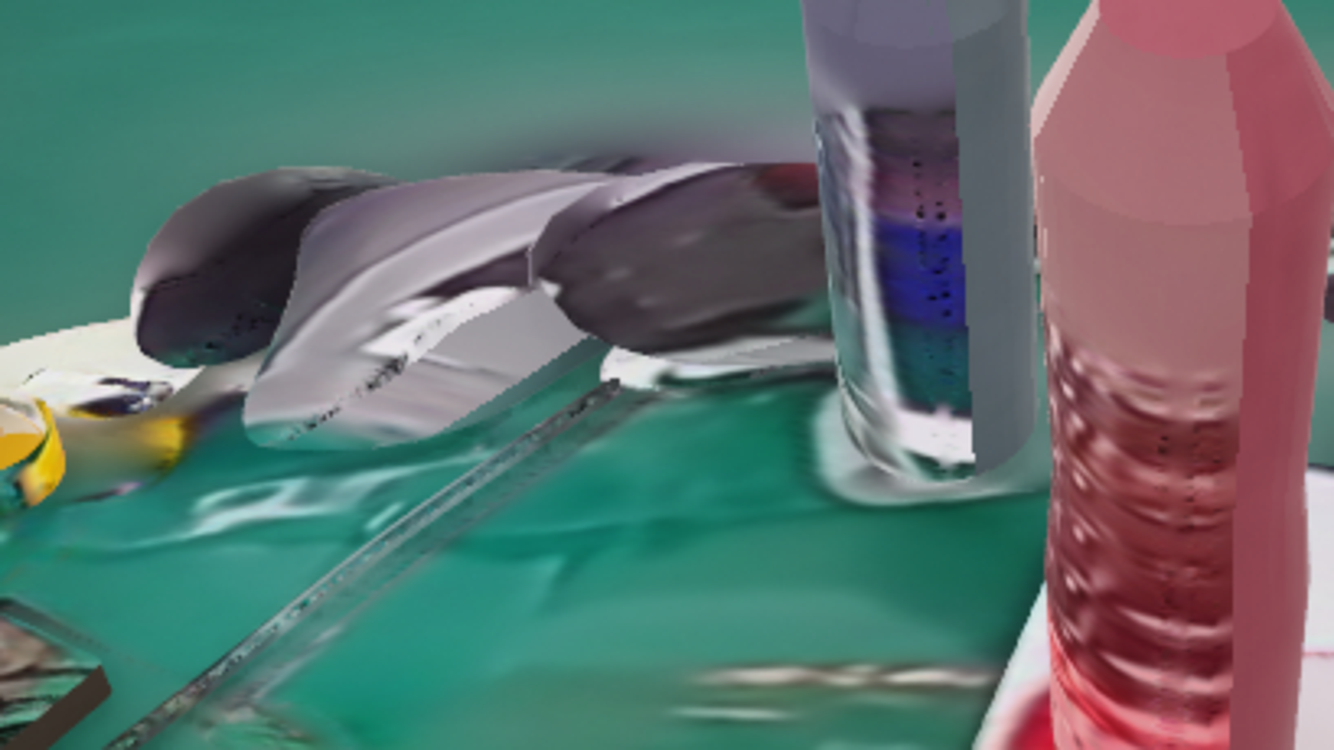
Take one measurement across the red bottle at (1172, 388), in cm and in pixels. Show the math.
True size ≈ 6.5 cm
Opposite edges: (1046, 388), (1313, 388)
Size in the image = 1313 - 1046 = 267 px
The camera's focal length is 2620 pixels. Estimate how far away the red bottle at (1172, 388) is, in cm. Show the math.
Distance from the camera = focal length · true size / size in the image = 2620 · 6.5 / 267 = 63.8 cm
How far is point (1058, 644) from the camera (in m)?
0.722
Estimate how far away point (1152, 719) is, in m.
0.708
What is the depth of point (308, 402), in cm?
87.6
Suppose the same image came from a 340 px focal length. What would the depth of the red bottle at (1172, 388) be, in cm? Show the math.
Distance from the camera = focal length · true size / size in the image = 340 · 6.5 / 267 = 8.3 cm
